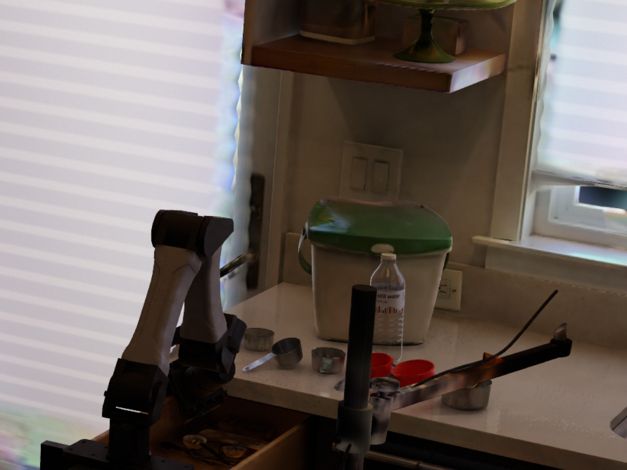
Looking at the metal measuring cup @ (321, 358), how wide is it?
6 centimeters
In this picture, how far from the camera is the steel measuring cup @ (290, 350)?
379 centimeters
